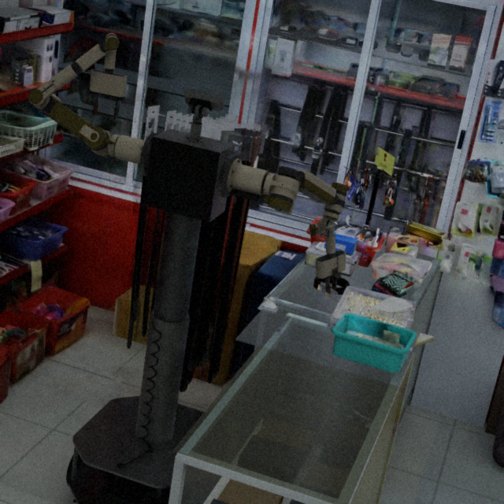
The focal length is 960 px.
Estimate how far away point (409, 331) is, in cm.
383.5
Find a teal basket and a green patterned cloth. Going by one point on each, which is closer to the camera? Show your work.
Teal basket: pixel (383, 343), depth ≈ 380.4 cm
Green patterned cloth: pixel (395, 286), depth ≈ 436.3 cm
Depths: 380.4 < 436.3
Closer to the camera: teal basket
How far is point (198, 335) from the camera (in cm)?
449.4
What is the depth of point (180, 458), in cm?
298.7
